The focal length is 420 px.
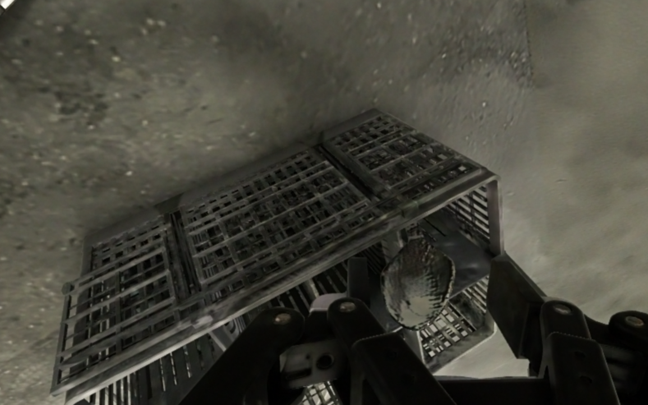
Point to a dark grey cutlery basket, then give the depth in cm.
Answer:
(226,297), 18.2 cm

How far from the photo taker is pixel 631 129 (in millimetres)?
441

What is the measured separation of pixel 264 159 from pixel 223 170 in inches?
1.03

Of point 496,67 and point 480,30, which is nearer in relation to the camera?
point 480,30

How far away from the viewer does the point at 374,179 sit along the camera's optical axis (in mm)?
225

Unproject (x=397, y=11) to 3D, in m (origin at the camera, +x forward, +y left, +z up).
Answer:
(0.271, -0.048, 0.118)

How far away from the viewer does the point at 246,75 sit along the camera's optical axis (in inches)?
10.01

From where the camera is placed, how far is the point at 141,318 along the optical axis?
0.192 metres

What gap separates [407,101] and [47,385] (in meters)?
0.323

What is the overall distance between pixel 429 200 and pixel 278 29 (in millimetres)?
131

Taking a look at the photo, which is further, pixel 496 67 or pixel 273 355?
pixel 496 67

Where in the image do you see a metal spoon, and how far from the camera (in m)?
(411, 278), 0.188 m

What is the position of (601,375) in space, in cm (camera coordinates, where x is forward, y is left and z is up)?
(8.2, -6.0, -3.7)

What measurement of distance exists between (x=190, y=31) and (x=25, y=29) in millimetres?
70

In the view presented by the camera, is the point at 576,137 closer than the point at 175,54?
No

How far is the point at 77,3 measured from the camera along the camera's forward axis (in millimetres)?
210

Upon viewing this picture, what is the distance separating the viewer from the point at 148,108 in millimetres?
242

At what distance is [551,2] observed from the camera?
0.314 meters

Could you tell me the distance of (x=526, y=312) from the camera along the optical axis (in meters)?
0.127
